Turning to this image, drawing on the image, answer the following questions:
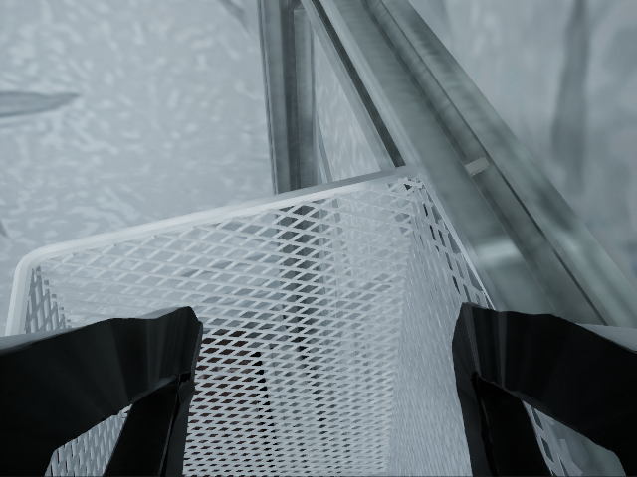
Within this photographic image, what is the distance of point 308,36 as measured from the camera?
394 millimetres

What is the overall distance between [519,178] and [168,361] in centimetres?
10.7

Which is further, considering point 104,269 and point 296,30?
point 296,30

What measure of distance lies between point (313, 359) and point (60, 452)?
1.572 feet

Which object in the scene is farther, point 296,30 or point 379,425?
point 296,30

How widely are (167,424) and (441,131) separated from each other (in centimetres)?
11.5

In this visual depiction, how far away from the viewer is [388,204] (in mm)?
167

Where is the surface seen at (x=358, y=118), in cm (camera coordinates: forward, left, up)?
(22.3, -1.5, 4.4)

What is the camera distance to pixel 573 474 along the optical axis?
0.11 m

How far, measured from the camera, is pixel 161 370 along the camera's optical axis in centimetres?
8.3

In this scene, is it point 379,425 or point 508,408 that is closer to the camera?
point 508,408

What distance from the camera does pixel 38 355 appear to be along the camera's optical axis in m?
0.05

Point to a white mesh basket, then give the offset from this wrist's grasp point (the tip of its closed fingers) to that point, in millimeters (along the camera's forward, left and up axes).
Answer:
(408,439), offset (120, -32, -56)

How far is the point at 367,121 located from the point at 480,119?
0.05m

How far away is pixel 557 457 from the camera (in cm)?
11.4

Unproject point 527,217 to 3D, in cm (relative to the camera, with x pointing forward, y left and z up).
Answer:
(15.5, -5.3, 0.5)

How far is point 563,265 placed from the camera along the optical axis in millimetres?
137

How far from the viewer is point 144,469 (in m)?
0.08
